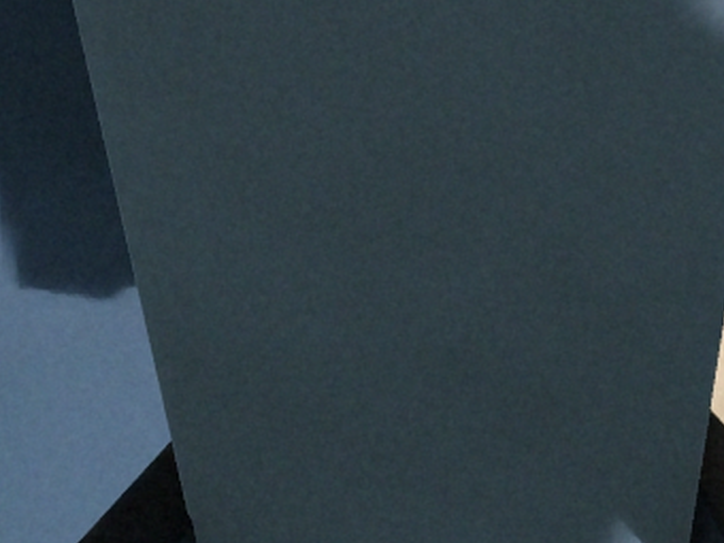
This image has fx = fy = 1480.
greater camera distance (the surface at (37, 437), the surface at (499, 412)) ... the surface at (37, 437)
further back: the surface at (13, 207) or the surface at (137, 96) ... the surface at (13, 207)
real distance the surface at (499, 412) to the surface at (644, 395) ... 0.9 centimetres
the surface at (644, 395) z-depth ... 8.6 centimetres
